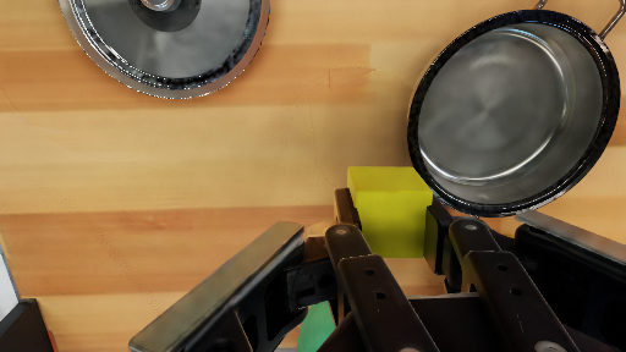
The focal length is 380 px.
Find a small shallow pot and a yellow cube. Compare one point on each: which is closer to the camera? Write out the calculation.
Small shallow pot: at (543, 81), depth ≈ 20.4 cm
Yellow cube: at (393, 203), depth ≈ 14.4 cm
Depths: 14.4 < 20.4
Closer: yellow cube
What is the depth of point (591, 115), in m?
0.192
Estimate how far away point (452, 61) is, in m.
0.199
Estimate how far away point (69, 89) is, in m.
0.202
